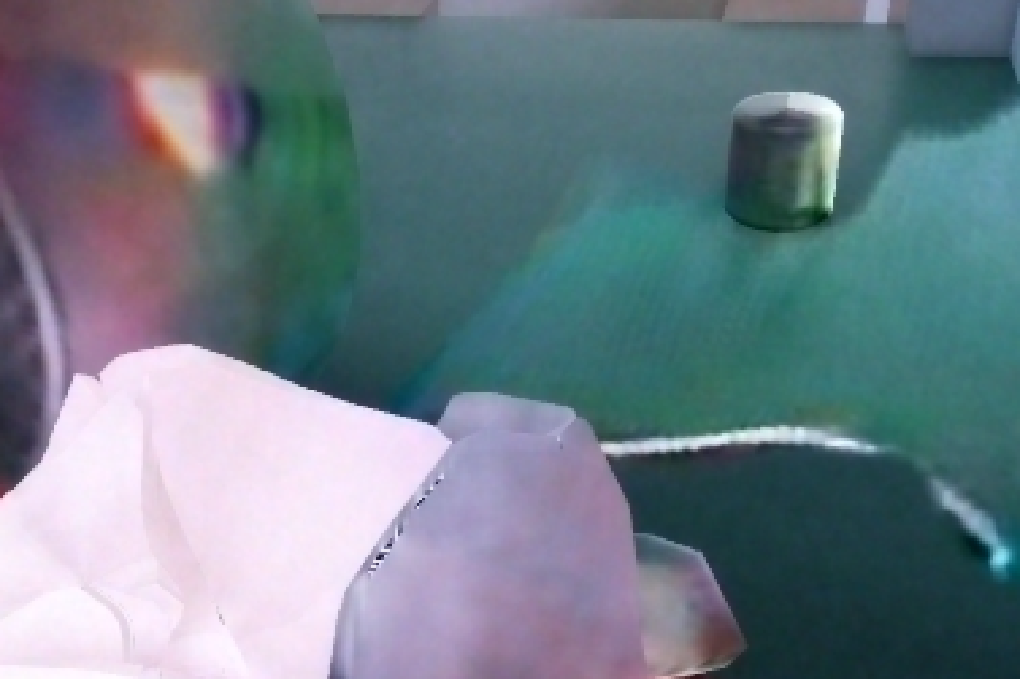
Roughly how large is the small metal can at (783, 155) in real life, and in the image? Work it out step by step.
True span ≈ 7.1 cm
Edge pixels: (777, 232), (789, 92)
Apparent span = sqrt((789 - 777)^2 + (232 - 92)^2) = 141 px
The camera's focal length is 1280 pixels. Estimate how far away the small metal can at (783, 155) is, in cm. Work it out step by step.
Distance = focal length * true span / apparent span = 1280 * 7.1 / 141 = 64.5 cm
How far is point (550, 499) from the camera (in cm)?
11.6
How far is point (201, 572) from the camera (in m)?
0.099
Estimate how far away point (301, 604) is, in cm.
10.6
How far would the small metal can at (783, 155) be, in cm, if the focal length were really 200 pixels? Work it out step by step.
Distance = focal length * true span / apparent span = 200 * 7.1 / 141 = 10.1 cm
